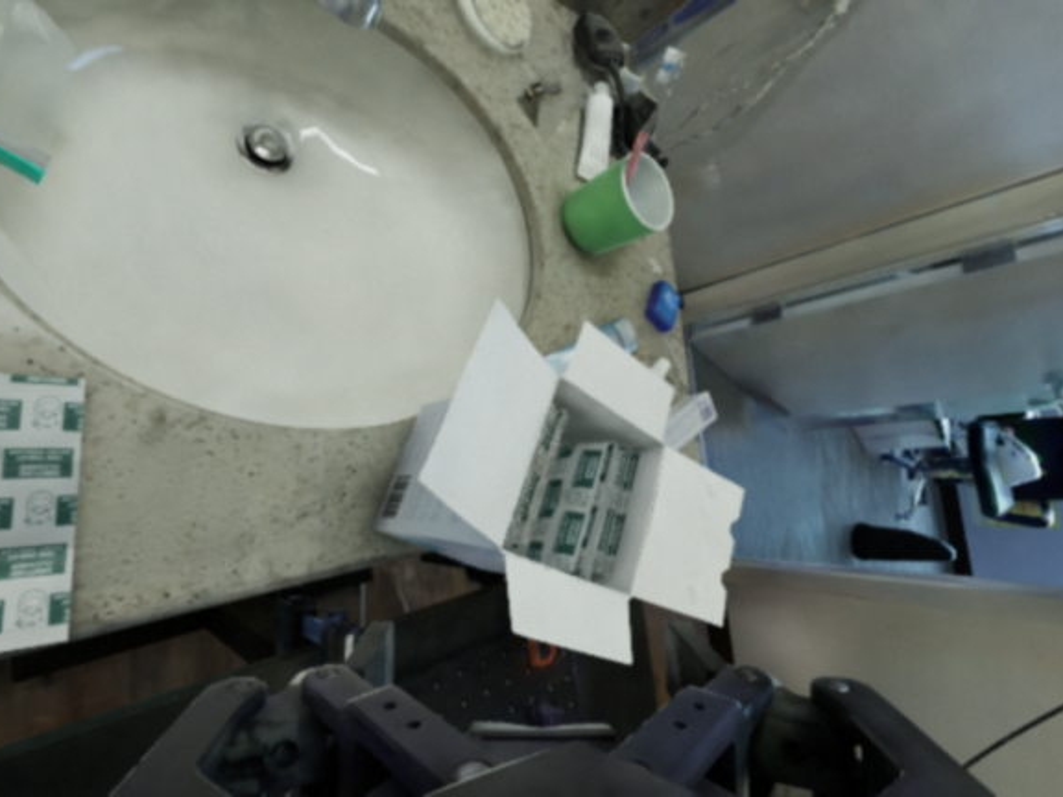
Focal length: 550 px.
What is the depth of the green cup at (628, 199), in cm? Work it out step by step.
Actual size ≈ 11.0 cm
Edge pixels: (564, 232), (667, 180)
Apparent size = √((667 - 564)² + (232 - 180)²) = 115 px
Distance = focal length · actual size / apparent size = 550 · 11.0 / 115 = 52.6 cm
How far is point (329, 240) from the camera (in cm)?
54.6
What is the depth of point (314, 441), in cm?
37.5
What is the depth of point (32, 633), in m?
0.27
